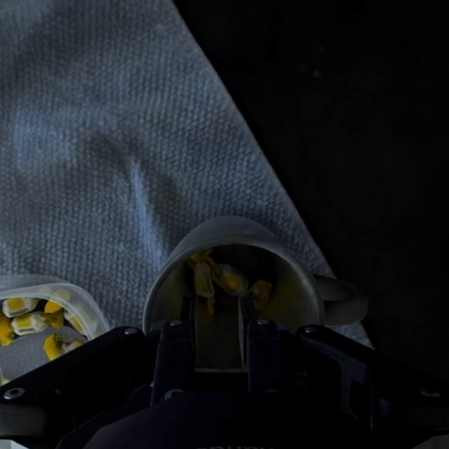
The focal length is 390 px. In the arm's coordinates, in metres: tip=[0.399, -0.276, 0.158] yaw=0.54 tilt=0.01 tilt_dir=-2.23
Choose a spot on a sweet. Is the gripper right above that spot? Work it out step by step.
Sweet: at (226, 281)
Where the gripper would land: (217, 276)
Gap right in the image ~ 0.007 m
Gap up in the image ~ -0.004 m
Image right, in the arm's axes = (cos(yaw), sin(yaw)) = (cos(0.54), sin(0.54)) = (0.858, 0.514)
Image up, in the arm's axes = (-sin(yaw), cos(yaw)) = (-0.514, 0.858)
Move = gap right * image right + gap up * image up = 0.007 * (0.858, 0.514) + (-0.004) * (-0.514, 0.858) = (0.008, 0.000) m
New position = tip + move = (0.399, -0.276) + (0.008, 0.000) = (0.407, -0.276) m
Length of the move = sqrt(0.008**2 + 0.000**2) = 0.008 m
Lined up (within 0.02 m)? 0.008 < 0.02, so yes
